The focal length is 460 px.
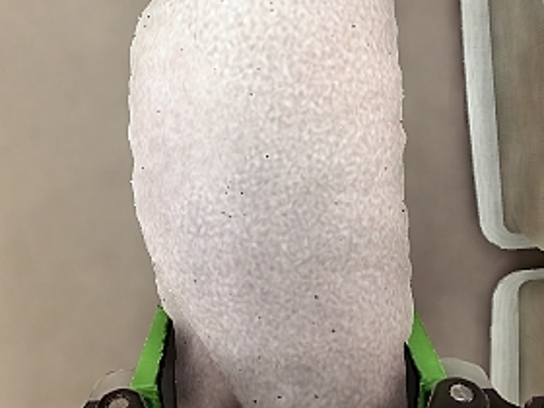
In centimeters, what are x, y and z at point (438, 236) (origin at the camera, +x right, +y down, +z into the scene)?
(7.8, 1.6, 22.0)

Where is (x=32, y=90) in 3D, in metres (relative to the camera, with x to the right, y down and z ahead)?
(-0.117, -0.055, 0.219)

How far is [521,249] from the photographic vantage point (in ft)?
0.720

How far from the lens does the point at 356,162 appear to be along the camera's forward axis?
0.379 feet

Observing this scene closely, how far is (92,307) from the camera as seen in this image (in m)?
0.225

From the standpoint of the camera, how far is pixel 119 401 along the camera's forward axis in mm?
109

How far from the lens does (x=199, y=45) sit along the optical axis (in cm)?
10.9

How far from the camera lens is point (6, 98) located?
22.0 centimetres

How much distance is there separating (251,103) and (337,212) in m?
0.034

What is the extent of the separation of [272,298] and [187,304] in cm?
2.4

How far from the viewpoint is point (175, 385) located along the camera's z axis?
0.138 meters

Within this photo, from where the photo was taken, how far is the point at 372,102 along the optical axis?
117 millimetres

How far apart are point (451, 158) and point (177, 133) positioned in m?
0.149

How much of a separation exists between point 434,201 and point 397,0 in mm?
93

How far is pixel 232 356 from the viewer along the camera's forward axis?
118mm

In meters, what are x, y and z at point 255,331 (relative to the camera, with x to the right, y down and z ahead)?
(-0.004, 0.032, 0.114)

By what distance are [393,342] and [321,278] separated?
0.029m
